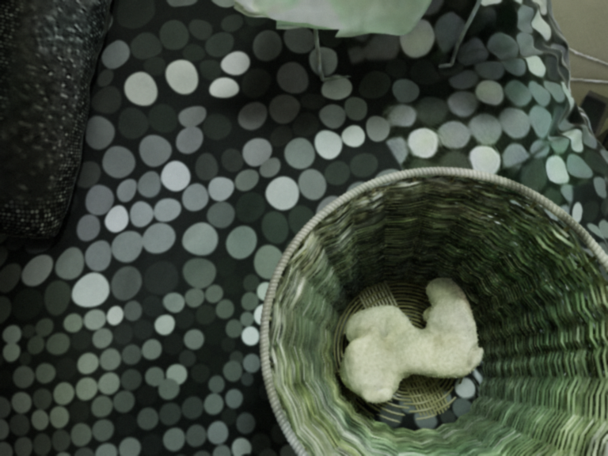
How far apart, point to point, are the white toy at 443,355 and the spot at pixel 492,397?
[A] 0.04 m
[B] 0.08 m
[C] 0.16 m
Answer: [B]
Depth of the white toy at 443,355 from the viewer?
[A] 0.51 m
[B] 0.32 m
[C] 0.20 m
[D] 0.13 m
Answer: [A]
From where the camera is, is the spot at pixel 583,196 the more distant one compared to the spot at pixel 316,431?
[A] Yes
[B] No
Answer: [A]
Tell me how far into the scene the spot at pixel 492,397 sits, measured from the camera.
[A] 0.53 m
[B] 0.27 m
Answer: [A]
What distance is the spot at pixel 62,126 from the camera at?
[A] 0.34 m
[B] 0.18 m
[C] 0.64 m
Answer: [C]
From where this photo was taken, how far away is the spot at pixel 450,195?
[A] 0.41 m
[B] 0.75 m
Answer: [A]
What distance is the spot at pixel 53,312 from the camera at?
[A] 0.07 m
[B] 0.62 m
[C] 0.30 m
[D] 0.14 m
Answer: [B]
